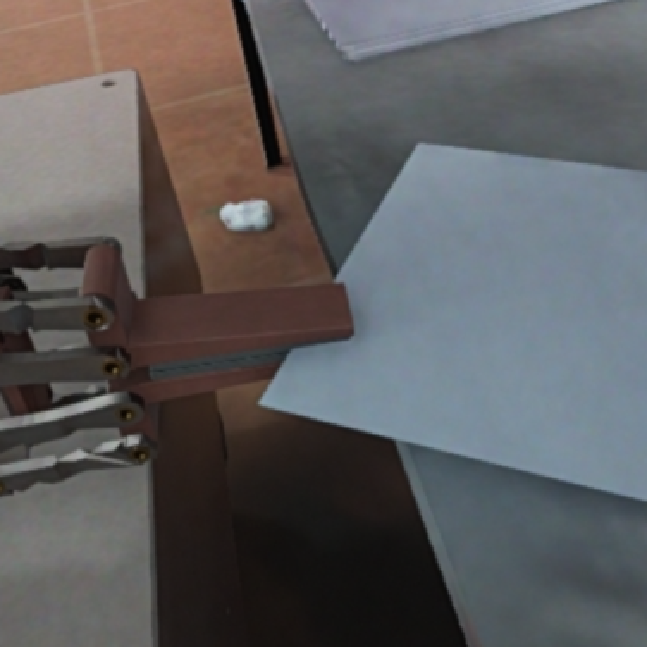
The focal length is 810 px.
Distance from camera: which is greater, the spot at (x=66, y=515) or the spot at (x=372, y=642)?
spot at (x=372, y=642)

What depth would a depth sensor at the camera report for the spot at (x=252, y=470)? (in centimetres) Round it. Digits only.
81

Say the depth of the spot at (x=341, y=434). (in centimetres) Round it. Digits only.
83

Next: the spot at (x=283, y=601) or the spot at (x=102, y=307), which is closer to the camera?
spot at (x=102, y=307)

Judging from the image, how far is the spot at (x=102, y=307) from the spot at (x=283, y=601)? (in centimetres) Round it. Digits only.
55

